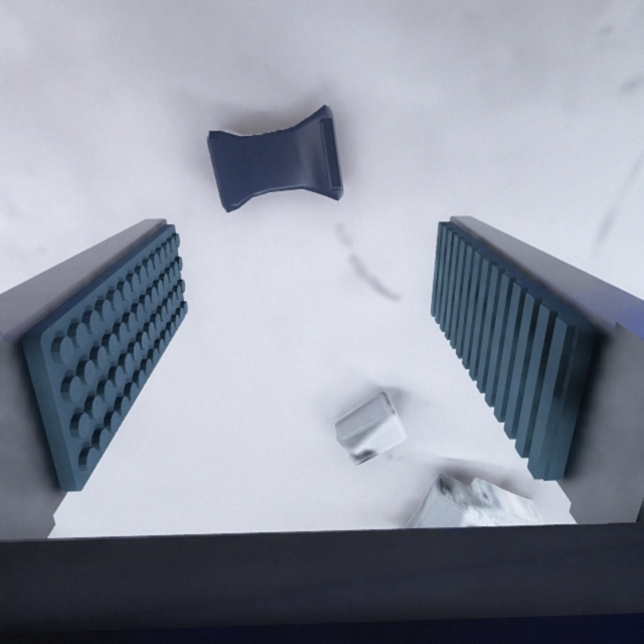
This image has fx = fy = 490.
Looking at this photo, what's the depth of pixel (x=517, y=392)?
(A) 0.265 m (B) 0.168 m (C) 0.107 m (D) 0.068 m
(D)
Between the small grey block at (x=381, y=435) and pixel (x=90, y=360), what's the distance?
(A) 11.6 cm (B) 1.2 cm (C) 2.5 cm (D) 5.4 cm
(A)
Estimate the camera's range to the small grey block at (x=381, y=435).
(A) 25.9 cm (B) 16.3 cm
(B)
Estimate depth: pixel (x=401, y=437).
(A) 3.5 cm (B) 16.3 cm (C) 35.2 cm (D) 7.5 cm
(B)
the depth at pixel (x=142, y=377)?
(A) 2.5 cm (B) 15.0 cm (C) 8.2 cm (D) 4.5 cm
(C)
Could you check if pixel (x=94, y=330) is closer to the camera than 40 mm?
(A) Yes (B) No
(B)
